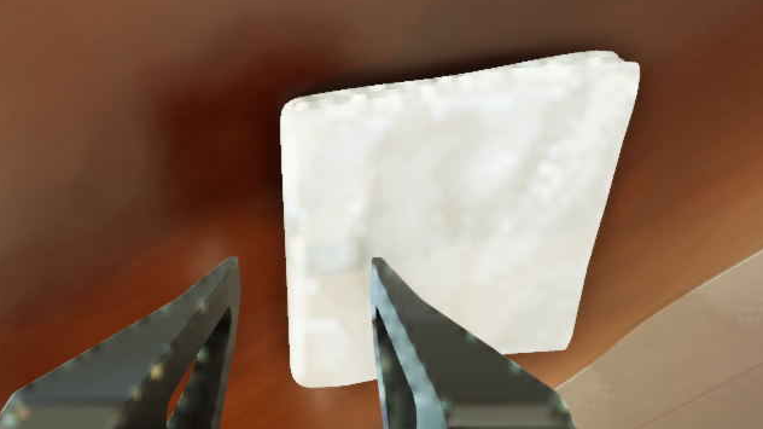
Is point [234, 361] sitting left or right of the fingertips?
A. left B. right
A.
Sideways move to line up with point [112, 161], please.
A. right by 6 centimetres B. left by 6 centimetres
B.
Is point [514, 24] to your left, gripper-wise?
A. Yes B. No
B.
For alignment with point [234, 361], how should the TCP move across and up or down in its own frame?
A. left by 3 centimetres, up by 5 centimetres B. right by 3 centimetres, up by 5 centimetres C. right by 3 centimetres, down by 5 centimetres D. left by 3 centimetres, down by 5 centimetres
D.
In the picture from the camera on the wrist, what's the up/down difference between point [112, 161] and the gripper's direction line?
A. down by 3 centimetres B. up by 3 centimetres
B.
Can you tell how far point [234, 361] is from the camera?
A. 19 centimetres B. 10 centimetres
A.
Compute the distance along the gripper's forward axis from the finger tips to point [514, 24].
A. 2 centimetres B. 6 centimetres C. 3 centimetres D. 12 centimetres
C.
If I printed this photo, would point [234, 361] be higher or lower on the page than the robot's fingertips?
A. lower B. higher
A.
